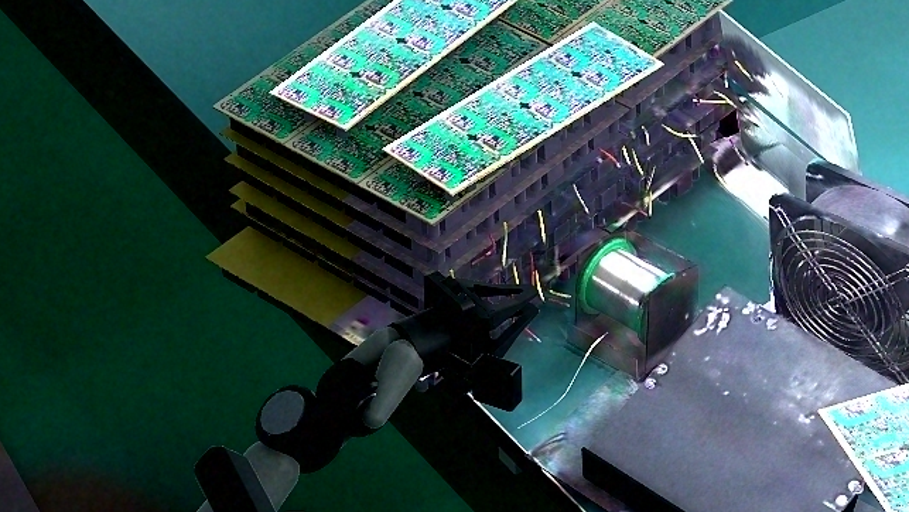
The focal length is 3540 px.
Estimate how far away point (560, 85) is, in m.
3.561
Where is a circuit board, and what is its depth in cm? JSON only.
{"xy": [506, 136], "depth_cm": 350.1}
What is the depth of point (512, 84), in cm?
356.6
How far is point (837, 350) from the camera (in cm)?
338.0
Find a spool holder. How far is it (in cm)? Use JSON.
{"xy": [648, 286], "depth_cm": 351.6}
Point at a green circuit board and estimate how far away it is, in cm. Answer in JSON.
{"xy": [904, 457], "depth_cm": 308.6}
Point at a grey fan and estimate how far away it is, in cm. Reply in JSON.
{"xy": [844, 262], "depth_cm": 333.6}
